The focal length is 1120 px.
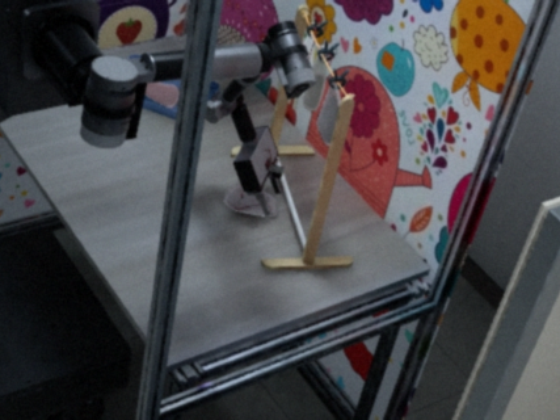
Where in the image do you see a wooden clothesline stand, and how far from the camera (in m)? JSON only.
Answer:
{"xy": [324, 200], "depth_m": 2.463}

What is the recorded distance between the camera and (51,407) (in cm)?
275.0

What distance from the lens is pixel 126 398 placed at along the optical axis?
3.158m

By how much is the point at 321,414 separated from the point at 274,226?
0.798 meters

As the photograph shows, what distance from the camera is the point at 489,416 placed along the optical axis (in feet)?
4.325

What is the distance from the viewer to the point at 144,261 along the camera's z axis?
8.216 ft

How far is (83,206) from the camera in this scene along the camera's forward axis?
8.563 ft

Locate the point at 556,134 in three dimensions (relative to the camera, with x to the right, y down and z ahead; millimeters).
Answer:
(816, -222, 3285)

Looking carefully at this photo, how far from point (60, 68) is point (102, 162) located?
69.5cm

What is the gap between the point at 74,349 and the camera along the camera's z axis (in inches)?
108.84

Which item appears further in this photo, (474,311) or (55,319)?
(474,311)

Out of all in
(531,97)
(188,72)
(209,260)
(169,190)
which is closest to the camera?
(188,72)

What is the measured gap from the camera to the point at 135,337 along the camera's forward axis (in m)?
3.336

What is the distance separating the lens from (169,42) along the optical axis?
320.7 cm

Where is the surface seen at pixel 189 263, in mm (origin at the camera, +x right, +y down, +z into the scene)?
(-204, 120, 2525)

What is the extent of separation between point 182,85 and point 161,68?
0.284m

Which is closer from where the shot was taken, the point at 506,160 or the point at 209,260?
the point at 209,260

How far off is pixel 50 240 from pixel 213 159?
54.6cm
